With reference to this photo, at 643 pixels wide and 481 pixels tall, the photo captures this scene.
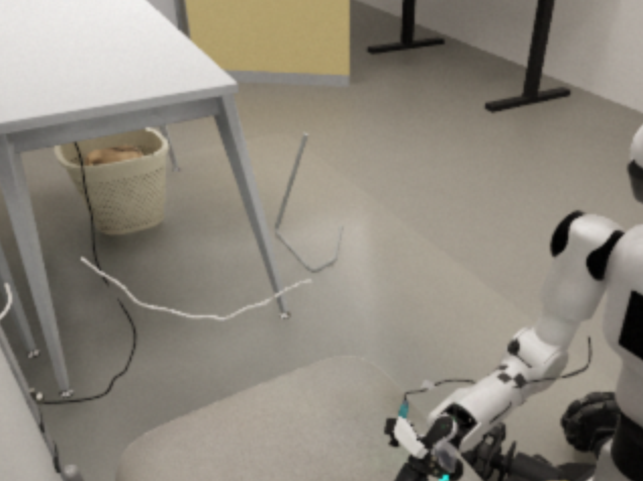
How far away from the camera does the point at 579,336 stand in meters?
1.905

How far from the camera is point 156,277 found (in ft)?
7.389

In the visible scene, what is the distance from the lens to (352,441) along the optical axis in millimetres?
1094

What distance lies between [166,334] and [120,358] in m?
0.154

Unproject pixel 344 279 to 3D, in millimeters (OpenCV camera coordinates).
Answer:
(89, 145, 2212)

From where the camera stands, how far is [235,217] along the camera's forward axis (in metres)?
2.611

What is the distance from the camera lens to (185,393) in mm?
1762

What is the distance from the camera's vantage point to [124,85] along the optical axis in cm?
161.0

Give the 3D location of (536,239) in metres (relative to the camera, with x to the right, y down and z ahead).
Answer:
(0.862, -0.002, 2.419)

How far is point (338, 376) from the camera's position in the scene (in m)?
1.257

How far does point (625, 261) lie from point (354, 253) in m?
1.603

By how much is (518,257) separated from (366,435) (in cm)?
140.6

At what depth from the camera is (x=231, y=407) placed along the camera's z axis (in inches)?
47.52

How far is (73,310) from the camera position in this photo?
210.6 cm

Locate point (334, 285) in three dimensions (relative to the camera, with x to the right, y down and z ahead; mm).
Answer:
(53, 164, 2182)
